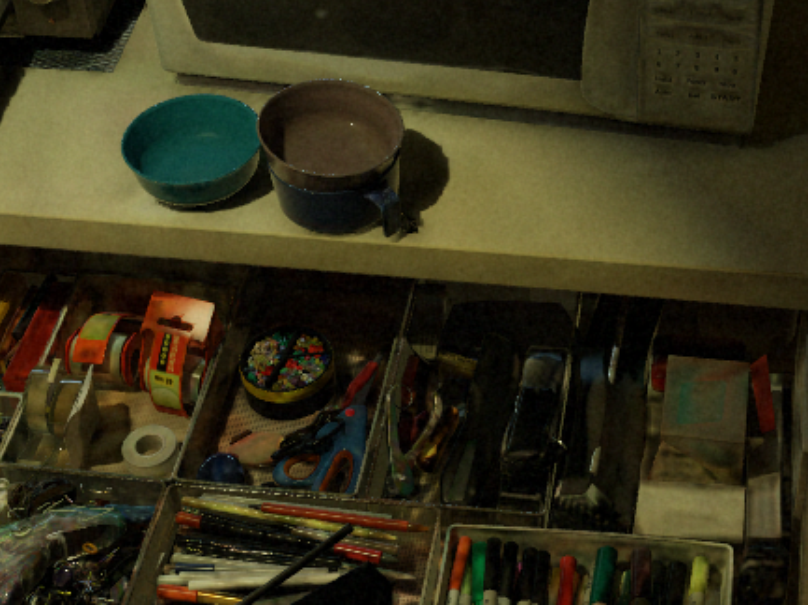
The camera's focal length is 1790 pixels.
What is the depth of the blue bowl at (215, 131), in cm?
149.2
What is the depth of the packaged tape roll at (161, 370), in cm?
163.6
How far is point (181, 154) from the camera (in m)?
1.516
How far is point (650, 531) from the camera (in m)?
1.411
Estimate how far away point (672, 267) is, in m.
1.399
